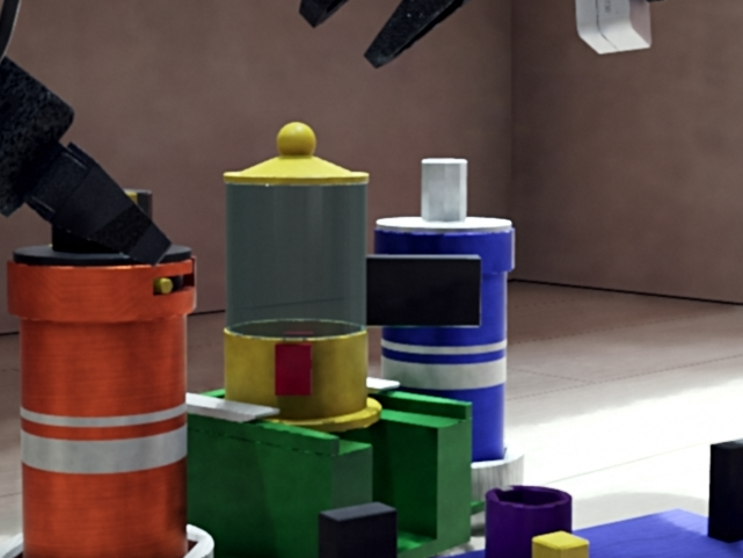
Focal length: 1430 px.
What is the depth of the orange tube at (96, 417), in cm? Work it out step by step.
True size: about 7.1 cm
Endpoints: (21, 419), (186, 416)
Apparent size = sqrt((186 - 21)^2 + (419 - 416)^2) = 165 px
Distance = focal length * true size / apparent size = 1430 * 7.1 / 165 = 61.5 cm
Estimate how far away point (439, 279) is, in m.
0.732
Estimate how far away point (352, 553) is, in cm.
53.0
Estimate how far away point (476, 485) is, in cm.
80.1
